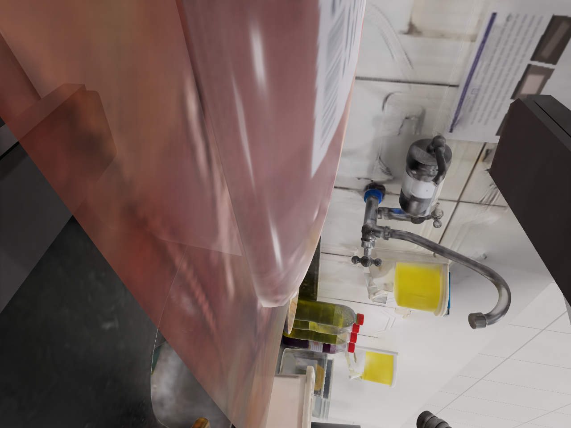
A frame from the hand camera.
Quick one: depth of the water filter at (x=427, y=178)?
=> Approx. 60.3 cm
Tell me the depth offset from the metal wall tap at (x=370, y=198) to the yellow detergent bottle at (x=343, y=314).
=> Approx. 30.9 cm
is the curved metal tap spout at (x=503, y=294) further away than 110 cm from cam
=> No
